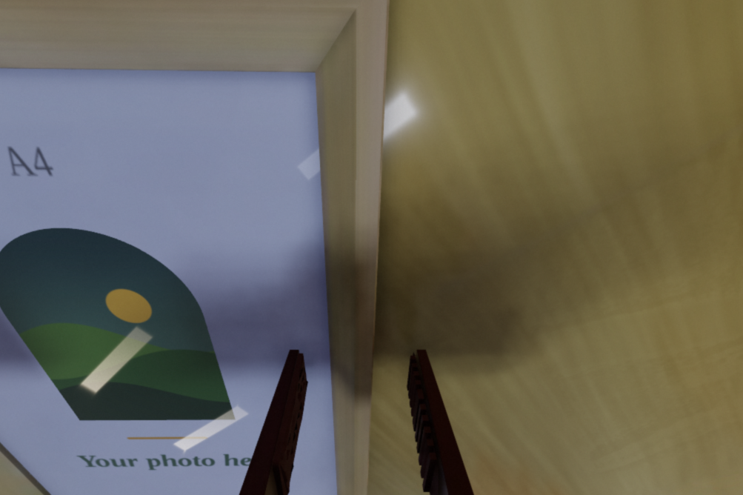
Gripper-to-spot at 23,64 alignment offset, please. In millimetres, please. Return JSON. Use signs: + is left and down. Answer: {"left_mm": 92, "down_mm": -114}
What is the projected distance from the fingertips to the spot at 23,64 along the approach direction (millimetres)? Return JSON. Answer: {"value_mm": 6}
